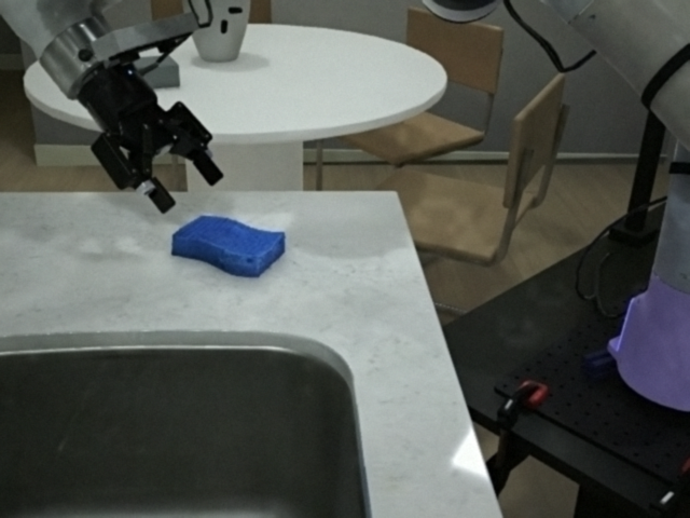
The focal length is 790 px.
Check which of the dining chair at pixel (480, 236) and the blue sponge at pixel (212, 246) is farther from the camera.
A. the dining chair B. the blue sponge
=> A
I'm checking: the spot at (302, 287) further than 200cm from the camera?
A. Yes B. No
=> B
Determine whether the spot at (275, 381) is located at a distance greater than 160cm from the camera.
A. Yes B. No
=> B
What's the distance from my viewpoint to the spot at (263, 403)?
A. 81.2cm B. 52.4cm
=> A
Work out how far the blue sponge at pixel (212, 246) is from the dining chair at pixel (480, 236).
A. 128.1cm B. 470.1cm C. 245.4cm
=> A
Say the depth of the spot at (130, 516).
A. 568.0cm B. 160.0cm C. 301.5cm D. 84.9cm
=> D
